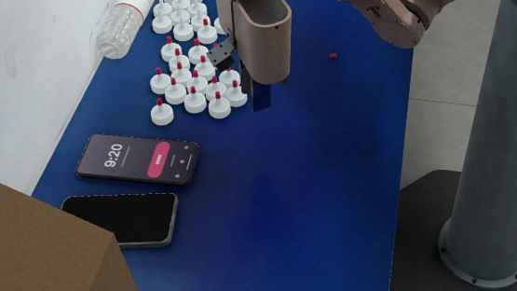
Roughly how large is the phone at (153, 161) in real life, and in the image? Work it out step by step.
Real size ≈ 16.6 cm
Edge pixels: (82, 155), (194, 165)
Size in pixels = √((194 - 82)² + (165 - 155)²) = 112 px
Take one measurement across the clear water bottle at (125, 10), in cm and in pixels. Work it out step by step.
Real size ≈ 5.5 cm
Edge pixels: (114, 5), (144, 20)
Size in pixels = √((144 - 114)² + (20 - 5)²) = 34 px
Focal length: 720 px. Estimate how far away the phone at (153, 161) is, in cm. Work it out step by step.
Distance from the camera = focal length · real size / size in pixels = 720 · 16.6 / 112 = 106.7 cm
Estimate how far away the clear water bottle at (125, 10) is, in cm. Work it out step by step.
Distance from the camera = focal length · real size / size in pixels = 720 · 5.5 / 34 = 116.5 cm
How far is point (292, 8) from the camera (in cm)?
128.3
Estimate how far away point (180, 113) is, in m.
1.11
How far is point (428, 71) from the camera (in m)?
2.18
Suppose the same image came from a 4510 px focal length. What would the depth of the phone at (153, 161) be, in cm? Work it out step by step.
Distance from the camera = focal length · real size / size in pixels = 4510 · 16.6 / 112 = 668.4 cm
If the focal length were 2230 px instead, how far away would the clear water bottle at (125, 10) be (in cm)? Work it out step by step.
Distance from the camera = focal length · real size / size in pixels = 2230 · 5.5 / 34 = 360.7 cm
